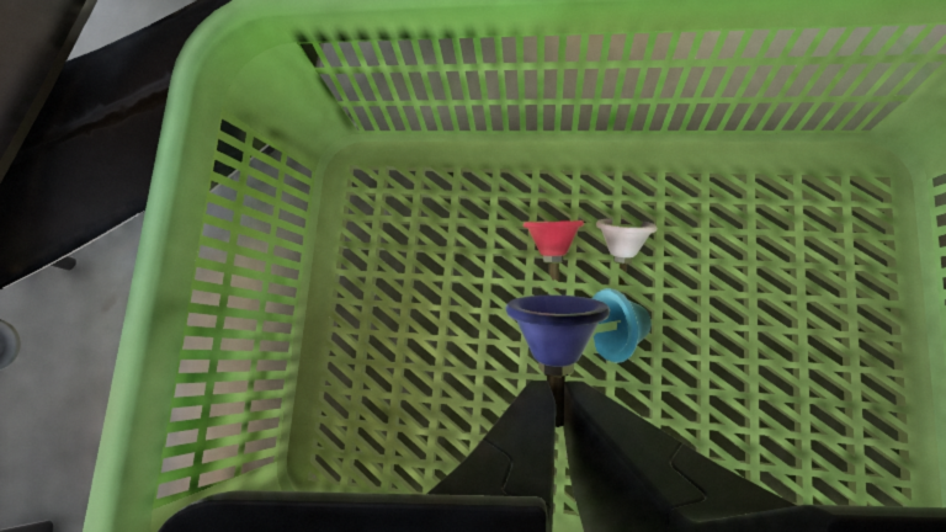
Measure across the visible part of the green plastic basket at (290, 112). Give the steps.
Physical size ≈ 26.4 cm
Edges: (134, 266), (940, 266)
Size in pixels = 940 − 134 = 806 px
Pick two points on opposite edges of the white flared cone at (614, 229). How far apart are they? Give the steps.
Physical size ≈ 1.9 cm
Edges: (600, 219), (640, 248)
Size in pixels = √((640 − 600)² + (248 − 219)²) = 49 px
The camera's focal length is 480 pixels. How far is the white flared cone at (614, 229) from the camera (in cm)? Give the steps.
Depth = focal length × physical size / size in pixels = 480 × 1.9 / 49 = 18.6 cm
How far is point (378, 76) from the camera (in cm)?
23.7
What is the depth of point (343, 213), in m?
0.203
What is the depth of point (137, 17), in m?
0.270
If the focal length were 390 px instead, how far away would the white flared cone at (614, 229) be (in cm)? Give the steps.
Depth = focal length × physical size / size in pixels = 390 × 1.9 / 49 = 15.1 cm
